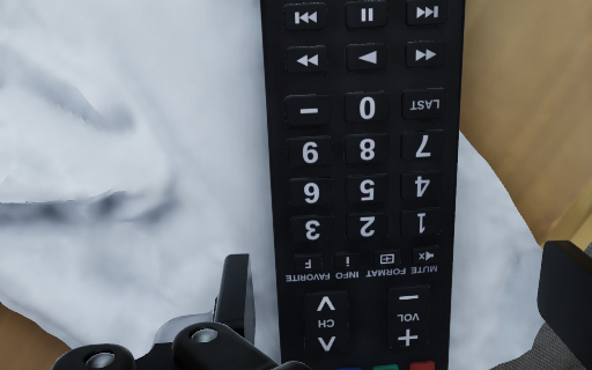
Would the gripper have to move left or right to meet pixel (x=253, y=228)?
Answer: left
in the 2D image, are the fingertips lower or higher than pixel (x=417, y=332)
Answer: higher
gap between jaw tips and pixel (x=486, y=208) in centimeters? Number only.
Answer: 3.4
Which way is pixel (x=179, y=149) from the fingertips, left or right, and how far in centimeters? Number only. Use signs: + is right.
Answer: -5.9
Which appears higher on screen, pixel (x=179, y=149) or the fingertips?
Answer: pixel (x=179, y=149)
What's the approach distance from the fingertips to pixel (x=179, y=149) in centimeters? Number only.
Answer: 1.0
